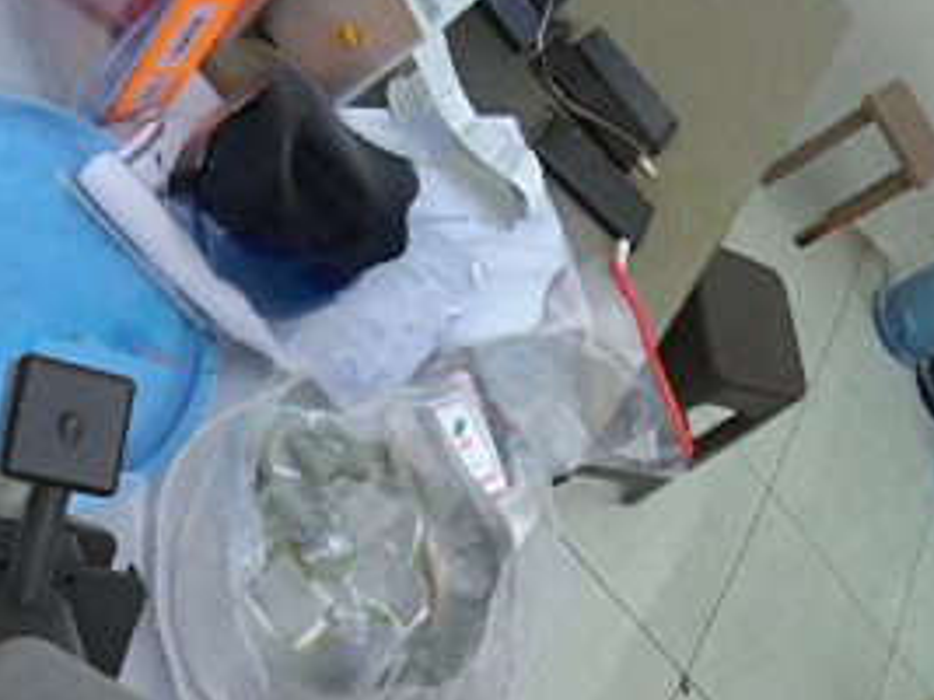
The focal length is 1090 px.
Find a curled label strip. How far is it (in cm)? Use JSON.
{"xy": [473, 162], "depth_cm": 106.0}
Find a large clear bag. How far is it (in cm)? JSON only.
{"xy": [201, 495], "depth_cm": 61.6}
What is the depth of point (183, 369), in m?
0.791
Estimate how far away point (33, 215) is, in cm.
76.5
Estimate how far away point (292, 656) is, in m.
0.588
